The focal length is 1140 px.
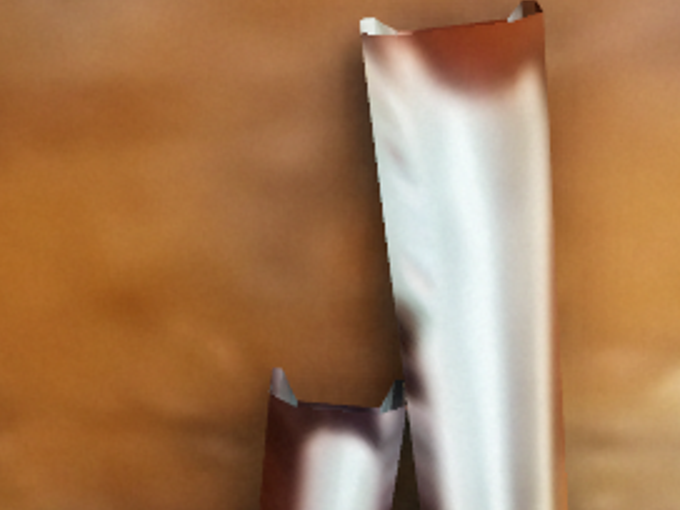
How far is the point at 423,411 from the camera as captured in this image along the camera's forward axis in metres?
0.076

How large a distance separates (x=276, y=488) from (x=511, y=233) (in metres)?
0.025

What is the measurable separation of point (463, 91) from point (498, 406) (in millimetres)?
22

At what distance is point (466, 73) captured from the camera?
0.216 feet

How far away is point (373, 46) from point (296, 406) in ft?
0.082

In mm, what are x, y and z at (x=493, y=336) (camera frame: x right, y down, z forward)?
(10, 5, 73)

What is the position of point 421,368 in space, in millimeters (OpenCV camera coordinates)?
(5, 8, 75)

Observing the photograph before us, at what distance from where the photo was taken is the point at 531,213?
0.070 m

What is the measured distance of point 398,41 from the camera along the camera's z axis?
6.5 centimetres

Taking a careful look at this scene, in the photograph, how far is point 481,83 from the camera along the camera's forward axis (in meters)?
0.066

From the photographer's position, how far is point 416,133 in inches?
2.66

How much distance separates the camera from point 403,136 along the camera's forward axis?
68 mm

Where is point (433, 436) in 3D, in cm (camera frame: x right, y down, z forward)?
(0.6, 1.2, 7.7)

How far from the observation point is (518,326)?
0.073 metres

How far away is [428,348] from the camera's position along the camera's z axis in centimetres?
7.4

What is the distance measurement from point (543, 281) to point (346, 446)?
18mm

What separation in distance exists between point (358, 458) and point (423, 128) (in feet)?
0.078
